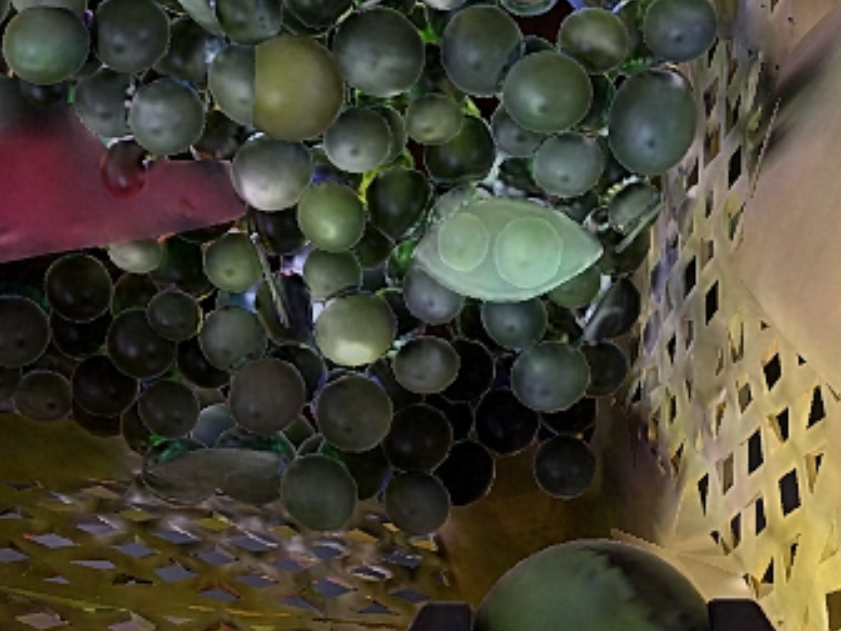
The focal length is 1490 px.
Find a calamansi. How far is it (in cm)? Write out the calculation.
Pixel: (279, 164)
Edge pixels: (233, 166), (312, 181)
Size in pixels = √((312 − 233)² + (181 − 166)²) = 80 px
Physical size ≈ 2.1 cm
Depth = focal length × physical size / size in pixels = 1490 × 2.1 / 80 = 39.1 cm
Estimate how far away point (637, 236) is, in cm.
40.8
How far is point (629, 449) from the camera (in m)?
0.436
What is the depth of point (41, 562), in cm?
37.8
